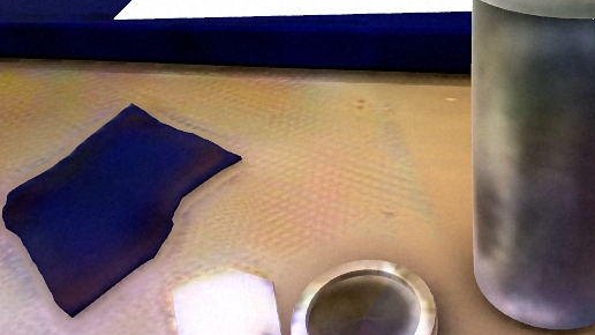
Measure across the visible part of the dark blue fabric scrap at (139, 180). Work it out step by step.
True size ≈ 10.3 cm
Edge pixels: (32, 261), (200, 136)
Size in pixels = √((200 − 32)² + (261 − 136)²) = 209 px
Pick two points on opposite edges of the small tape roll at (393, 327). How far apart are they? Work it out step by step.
True size ≈ 5.2 cm
Edge pixels: (290, 325), (437, 325)
Size in pixels = 437 − 290 = 147 px
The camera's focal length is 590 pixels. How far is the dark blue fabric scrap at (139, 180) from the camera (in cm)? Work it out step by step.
Depth = focal length × true size ÷ size in pixels = 590 × 10.3 ÷ 209 = 29.1 cm
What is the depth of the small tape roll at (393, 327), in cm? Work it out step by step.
Depth = focal length × true size ÷ size in pixels = 590 × 5.2 ÷ 147 = 20.9 cm
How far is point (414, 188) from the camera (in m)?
0.278
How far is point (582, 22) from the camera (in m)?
0.137
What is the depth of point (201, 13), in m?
0.402
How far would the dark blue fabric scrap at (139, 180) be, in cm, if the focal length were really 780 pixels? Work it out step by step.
Depth = focal length × true size ÷ size in pixels = 780 × 10.3 ÷ 209 = 38.4 cm
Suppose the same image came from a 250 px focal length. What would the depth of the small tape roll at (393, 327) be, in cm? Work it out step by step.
Depth = focal length × true size ÷ size in pixels = 250 × 5.2 ÷ 147 = 8.8 cm
